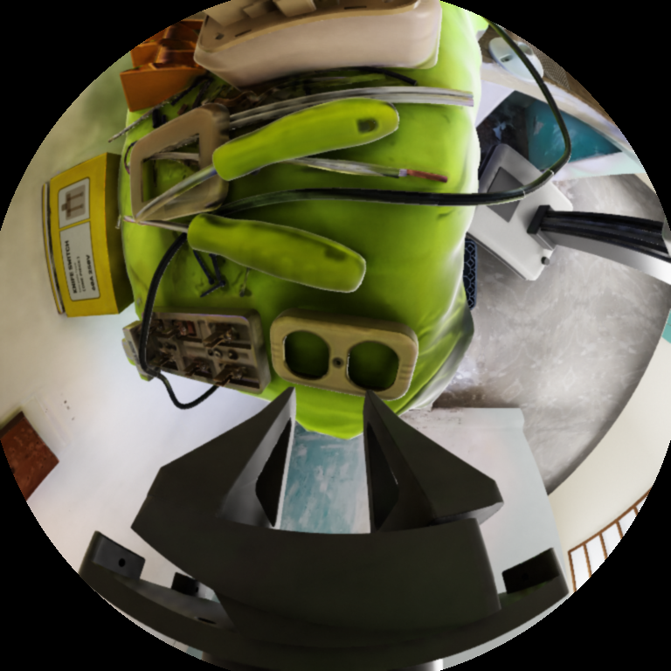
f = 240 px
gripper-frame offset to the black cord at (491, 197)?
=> right 7.6 centimeters / up 9.8 centimeters / forward 1.8 centimeters
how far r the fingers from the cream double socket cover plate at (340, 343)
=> 3.1 centimeters
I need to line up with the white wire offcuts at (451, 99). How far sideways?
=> right 5.8 centimeters
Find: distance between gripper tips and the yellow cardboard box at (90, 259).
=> 25.7 centimeters
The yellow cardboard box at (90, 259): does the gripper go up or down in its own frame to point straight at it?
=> up
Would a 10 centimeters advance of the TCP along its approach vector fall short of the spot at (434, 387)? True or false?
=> false
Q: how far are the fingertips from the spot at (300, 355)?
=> 5.2 centimeters
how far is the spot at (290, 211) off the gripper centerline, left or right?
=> left 2.2 centimeters
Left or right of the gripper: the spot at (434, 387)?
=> right
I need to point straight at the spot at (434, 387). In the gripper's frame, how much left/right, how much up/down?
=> right 8.3 centimeters / down 4.2 centimeters
